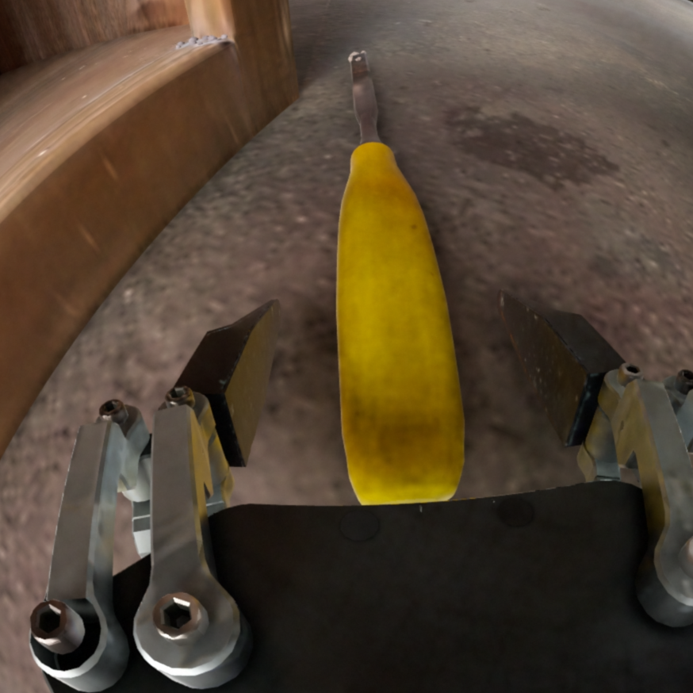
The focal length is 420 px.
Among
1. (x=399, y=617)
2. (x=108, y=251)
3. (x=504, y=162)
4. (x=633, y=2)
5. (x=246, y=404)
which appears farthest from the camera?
(x=633, y=2)

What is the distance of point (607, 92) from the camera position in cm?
25.4

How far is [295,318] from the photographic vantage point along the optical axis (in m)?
0.15

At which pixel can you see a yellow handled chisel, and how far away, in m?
(377, 231), 0.122 m

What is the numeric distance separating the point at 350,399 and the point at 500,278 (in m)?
0.09

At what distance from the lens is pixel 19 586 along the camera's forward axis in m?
0.10

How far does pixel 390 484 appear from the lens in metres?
0.09

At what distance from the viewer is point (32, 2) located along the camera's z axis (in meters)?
0.20

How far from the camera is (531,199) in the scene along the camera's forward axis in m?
0.18

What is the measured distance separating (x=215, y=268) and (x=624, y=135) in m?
0.28

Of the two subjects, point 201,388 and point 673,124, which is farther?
point 673,124

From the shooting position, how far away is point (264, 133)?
0.22 m

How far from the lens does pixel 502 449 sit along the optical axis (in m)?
0.12

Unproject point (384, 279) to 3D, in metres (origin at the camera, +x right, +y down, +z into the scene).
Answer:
(0.010, -0.018, 0.112)

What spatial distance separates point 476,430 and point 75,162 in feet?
0.55

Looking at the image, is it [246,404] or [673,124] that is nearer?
[246,404]

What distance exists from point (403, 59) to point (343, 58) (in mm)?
49

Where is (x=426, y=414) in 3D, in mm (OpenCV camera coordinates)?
(18, 15, 92)
